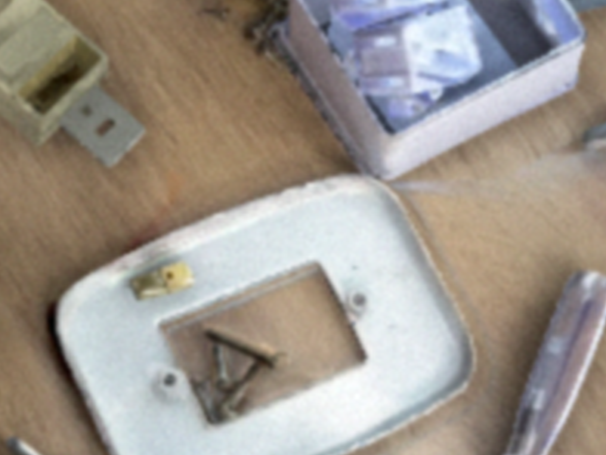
Along the camera's viewing axis, the clear purple tester screwdriver at pixel 558,385 is 118.0cm out.
From where the picture was taken, the white wall plate at pixel 437,348 is about 119.5cm away.
As far as I can tell, pixel 264,202 is 120.0cm from the camera.
Pixel 437,57 is at a depth of 116.7cm.
The segment joining the white wall plate at pixel 437,348 and the clear purple tester screwdriver at pixel 558,385 has a length of 4.4cm.
The distance between the lens and pixel 363,280 is 120.0cm.
